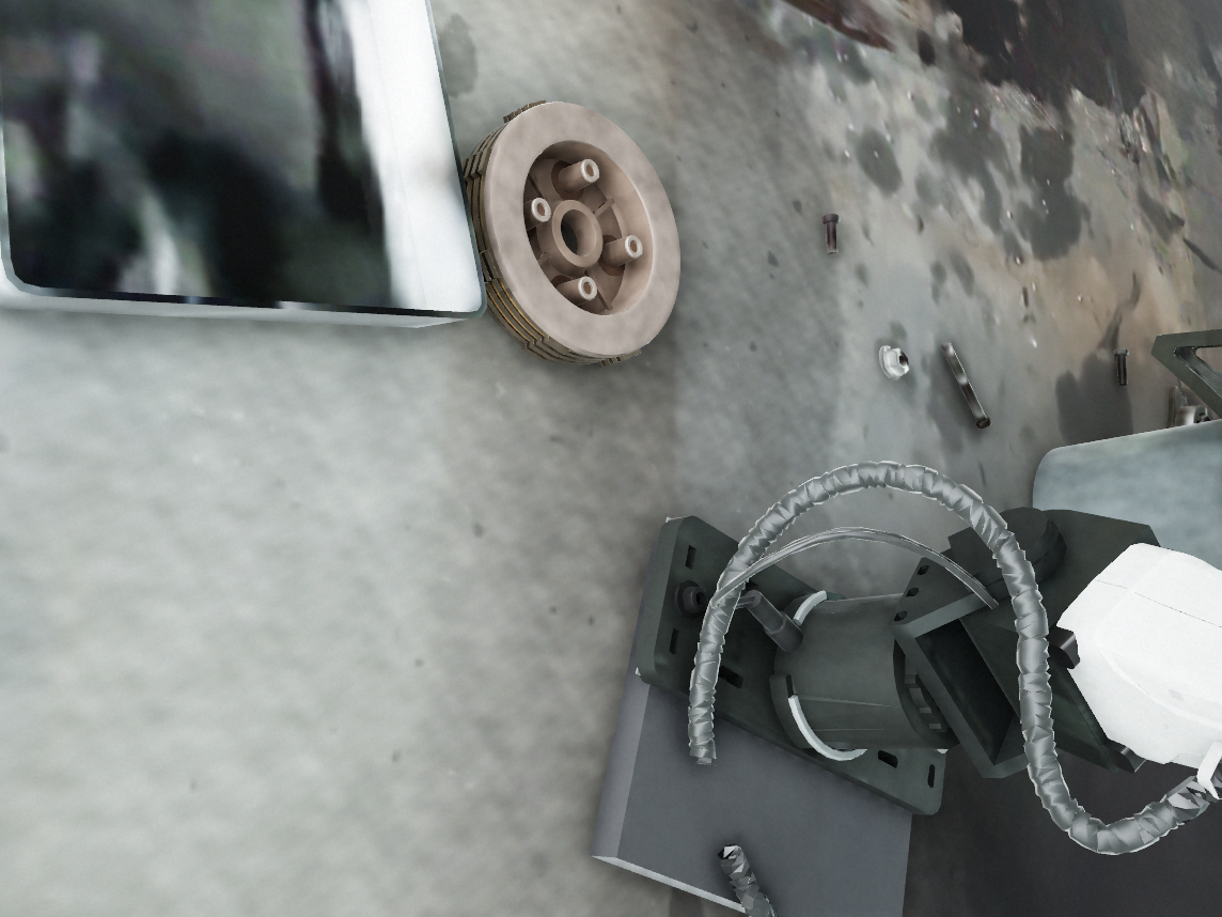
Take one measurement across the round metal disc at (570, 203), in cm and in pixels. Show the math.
Physical size ≈ 10.6 cm
Opposite edges: (553, 102), (598, 366)
Size in the image = √((598 − 553)² + (366 − 102)²) = 268 px
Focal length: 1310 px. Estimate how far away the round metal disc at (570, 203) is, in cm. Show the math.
Distance from the camera = focal length × physical size ÷ size in the image = 1310 × 10.6 ÷ 268 = 51.8 cm
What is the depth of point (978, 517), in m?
0.446
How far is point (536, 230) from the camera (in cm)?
52.1
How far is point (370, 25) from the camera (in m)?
0.490
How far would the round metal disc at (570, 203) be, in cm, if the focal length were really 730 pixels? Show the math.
Distance from the camera = focal length × physical size ÷ size in the image = 730 × 10.6 ÷ 268 = 28.9 cm
